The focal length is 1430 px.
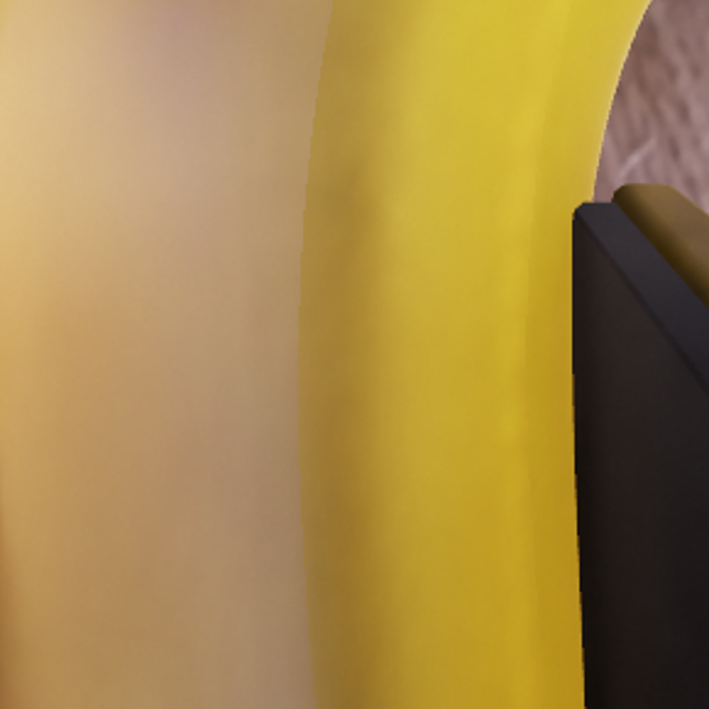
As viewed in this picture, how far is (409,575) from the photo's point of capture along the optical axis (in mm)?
71

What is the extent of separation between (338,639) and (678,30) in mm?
198

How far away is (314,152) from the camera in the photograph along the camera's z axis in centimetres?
7.4

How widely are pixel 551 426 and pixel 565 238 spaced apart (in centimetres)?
1.2

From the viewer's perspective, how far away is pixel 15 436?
0.075 m

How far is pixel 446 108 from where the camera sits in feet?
0.259

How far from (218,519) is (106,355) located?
0.011 m

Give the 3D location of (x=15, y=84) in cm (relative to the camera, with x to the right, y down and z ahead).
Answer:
(-1.9, -1.5, 8.2)

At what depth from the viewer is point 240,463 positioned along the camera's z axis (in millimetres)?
70

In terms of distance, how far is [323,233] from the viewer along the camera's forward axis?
0.241 ft

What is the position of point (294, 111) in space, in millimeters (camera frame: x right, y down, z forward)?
(-3, -12, 75)

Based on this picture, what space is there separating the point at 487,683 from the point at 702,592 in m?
0.016

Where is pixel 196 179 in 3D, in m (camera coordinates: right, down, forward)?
(-0.008, -0.009, 0.075)

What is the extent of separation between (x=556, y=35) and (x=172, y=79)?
24 mm

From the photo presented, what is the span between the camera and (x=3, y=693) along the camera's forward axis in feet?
0.237

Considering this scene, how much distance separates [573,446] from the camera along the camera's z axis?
0.086m

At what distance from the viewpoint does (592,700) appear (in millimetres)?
80
